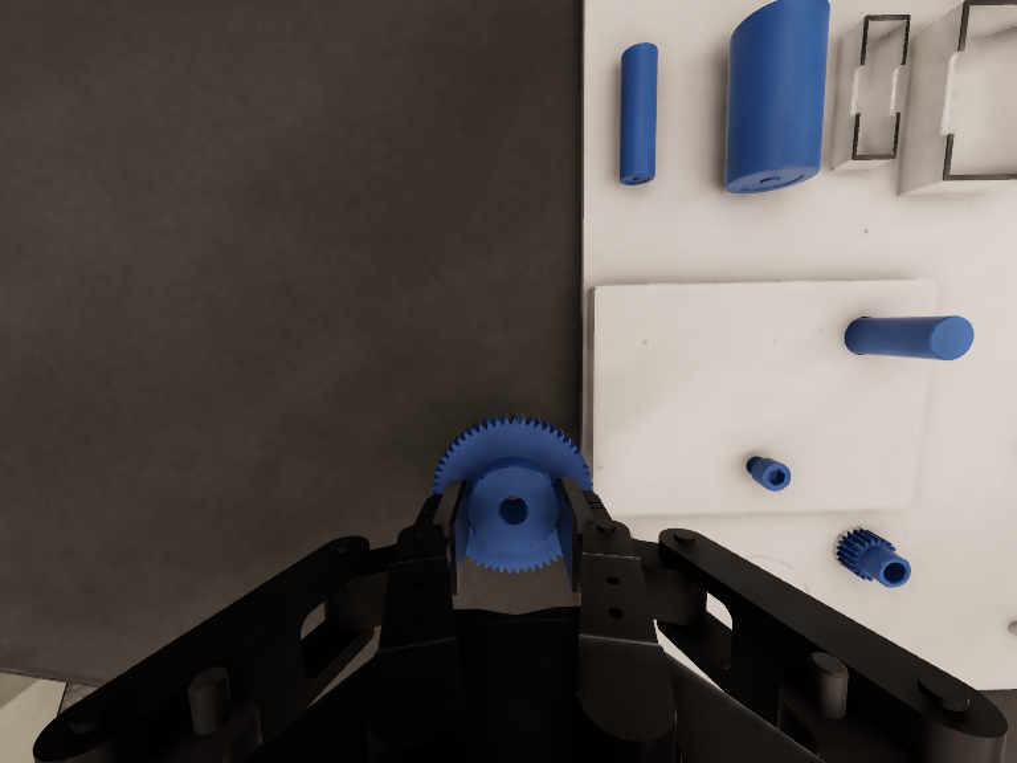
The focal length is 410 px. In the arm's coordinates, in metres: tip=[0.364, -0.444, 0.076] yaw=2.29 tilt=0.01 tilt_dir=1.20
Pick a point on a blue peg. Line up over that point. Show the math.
Blue peg: pixel (902, 343)
Going straight down, the gripper lands at: (510, 457)
Error right in the picture ≈ 0.150 m
Error up in the picture ≈ 0.056 m
Picture right, in the arm's axes = (cos(yaw), sin(yaw)) = (cos(2.29), sin(2.29)) = (-0.659, 0.752)
Picture up, in the arm's axes = (-sin(yaw), cos(yaw)) = (-0.752, -0.659)
Move = error right · picture right + error up · picture up = 0.150 · (-0.659, 0.752) + 0.056 · (-0.752, -0.659) = (-0.141, 0.076) m
Goal = tip + move = (0.364, -0.444) + (-0.141, 0.076) = (0.223, -0.368) m
Distance to move = √((-0.141)² + 0.076²) = 0.160 m
Lined up already (within 0.02 m)? 0.160 ≥ 0.02, so no
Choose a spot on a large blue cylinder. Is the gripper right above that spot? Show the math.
Large blue cylinder: pixel (767, 49)
Going straight down, the gripper lands at: (510, 457)
Error right in the picture ≈ 0.098 m
Error up in the picture ≈ 0.165 m
Picture right, in the arm's axes = (cos(yaw), sin(yaw)) = (cos(2.29), sin(2.29)) = (-0.659, 0.752)
Picture up, in the arm's axes = (-sin(yaw), cos(yaw)) = (-0.752, -0.659)
Move = error right · picture right + error up · picture up = 0.098 · (-0.659, 0.752) + 0.165 · (-0.752, -0.659) = (-0.189, -0.035) m
Goal = tip + move = (0.364, -0.444) + (-0.189, -0.035) = (0.175, -0.479) m
Distance to move = √((-0.189)² + (-0.035)²) = 0.192 m
Lined up (within 0.02 m)? 0.192 ≥ 0.02, so no
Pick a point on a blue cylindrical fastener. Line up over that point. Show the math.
Blue cylindrical fastener: pixel (768, 466)
Going straight down, the gripper lands at: (510, 457)
Error right in the picture ≈ 0.110 m
Error up in the picture ≈ 0.005 m (as if seen from straight overhead; perspective puts the point's pixel below the landing spot)
Picture right, in the arm's axes = (cos(yaw), sin(yaw)) = (cos(2.29), sin(2.29)) = (-0.659, 0.752)
Picture up, in the arm's axes = (-sin(yaw), cos(yaw)) = (-0.752, -0.659)
Move = error right · picture right + error up · picture up = 0.110 · (-0.659, 0.752) + 0.005 · (-0.752, -0.659) = (-0.076, 0.079) m
Goal = tip + move = (0.364, -0.444) + (-0.076, 0.079) = (0.288, -0.365) m
Distance to move = √((-0.076)² + 0.079²) = 0.110 m
Lined up already (within 0.02 m)? 0.110 ≥ 0.02, so no
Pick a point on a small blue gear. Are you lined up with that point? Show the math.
Small blue gear: pixel (879, 563)
Going straight down, the gripper lands at: (510, 457)
Error right in the picture ≈ 0.170 m
Error up in the picture ≈ -0.047 m
Picture right, in the arm's axes = (cos(yaw), sin(yaw)) = (cos(2.29), sin(2.29)) = (-0.659, 0.752)
Picture up, in the arm's axes = (-sin(yaw), cos(yaw)) = (-0.752, -0.659)
Move = error right · picture right + error up · picture up = 0.170 · (-0.659, 0.752) + (-0.047) · (-0.752, -0.659) = (-0.077, 0.159) m
Goal = tip + move = (0.364, -0.444) + (-0.077, 0.159) = (0.287, -0.285) m
Distance to move = √((-0.077)² + 0.159²) = 0.177 m
Lined up (within 0.02 m)? 0.177 ≥ 0.02, so no
